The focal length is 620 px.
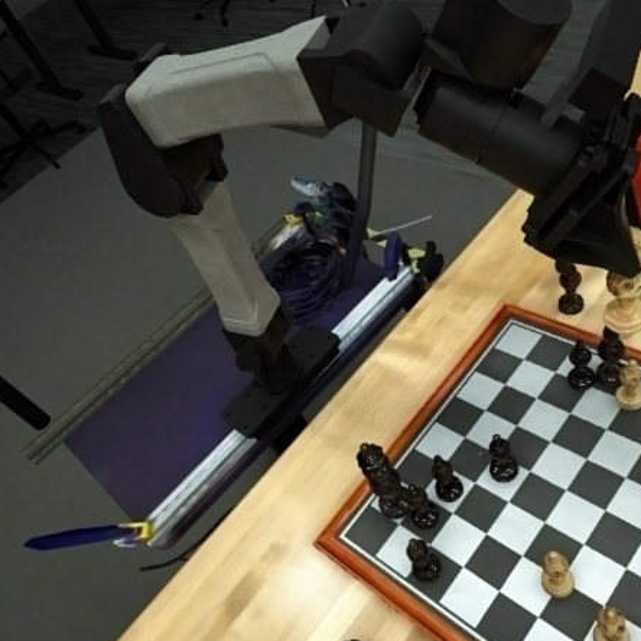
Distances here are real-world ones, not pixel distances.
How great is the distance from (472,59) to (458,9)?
0.030 m

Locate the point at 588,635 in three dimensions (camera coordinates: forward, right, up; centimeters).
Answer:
(49.4, 22.4, -26.5)

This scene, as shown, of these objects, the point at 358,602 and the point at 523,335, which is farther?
the point at 523,335

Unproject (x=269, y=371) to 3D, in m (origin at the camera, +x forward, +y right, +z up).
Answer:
(0.857, -0.069, -0.072)

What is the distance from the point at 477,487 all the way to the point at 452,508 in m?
0.034

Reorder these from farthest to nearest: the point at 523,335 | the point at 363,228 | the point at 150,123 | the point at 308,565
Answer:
the point at 363,228
the point at 523,335
the point at 308,565
the point at 150,123

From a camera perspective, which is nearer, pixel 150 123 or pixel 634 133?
pixel 634 133

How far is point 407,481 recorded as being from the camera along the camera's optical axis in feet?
2.124

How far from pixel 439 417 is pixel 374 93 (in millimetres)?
378

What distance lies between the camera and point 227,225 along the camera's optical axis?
2.221 feet

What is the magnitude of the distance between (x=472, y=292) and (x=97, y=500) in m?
1.679

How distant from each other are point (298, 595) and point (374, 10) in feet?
1.743

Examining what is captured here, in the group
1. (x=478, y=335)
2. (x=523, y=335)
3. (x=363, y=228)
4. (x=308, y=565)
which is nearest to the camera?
(x=308, y=565)

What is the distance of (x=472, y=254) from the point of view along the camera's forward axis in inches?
34.16

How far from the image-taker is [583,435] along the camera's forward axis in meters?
0.614

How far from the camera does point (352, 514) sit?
64.3 centimetres

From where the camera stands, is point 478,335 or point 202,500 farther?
point 202,500

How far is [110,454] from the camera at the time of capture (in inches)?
38.35

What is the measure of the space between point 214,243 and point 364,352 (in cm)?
148.2

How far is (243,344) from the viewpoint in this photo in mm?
794

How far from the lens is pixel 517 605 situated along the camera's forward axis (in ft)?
1.735

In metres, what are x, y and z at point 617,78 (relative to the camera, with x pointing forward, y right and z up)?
(0.350, 0.165, 0.134)

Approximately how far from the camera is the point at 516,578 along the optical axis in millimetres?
545
